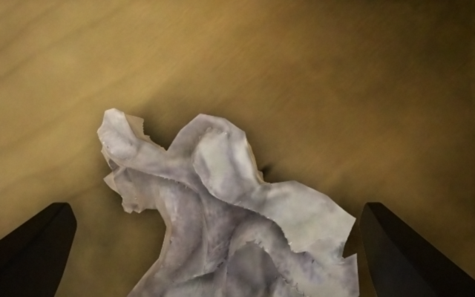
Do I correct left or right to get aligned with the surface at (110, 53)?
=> Pretty sure it's left.
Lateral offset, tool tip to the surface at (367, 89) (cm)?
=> Estimate: 5.8 centimetres to the right.
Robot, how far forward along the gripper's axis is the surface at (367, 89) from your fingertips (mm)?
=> Looks like 51 millimetres.
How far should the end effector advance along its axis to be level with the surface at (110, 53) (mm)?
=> Roughly 62 millimetres.
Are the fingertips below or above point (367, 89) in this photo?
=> In the photo, the fingertips are below point (367, 89).
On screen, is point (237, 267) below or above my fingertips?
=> In the picture, point (237, 267) is below the fingertips.
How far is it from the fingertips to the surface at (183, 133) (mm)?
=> Close to 27 millimetres.
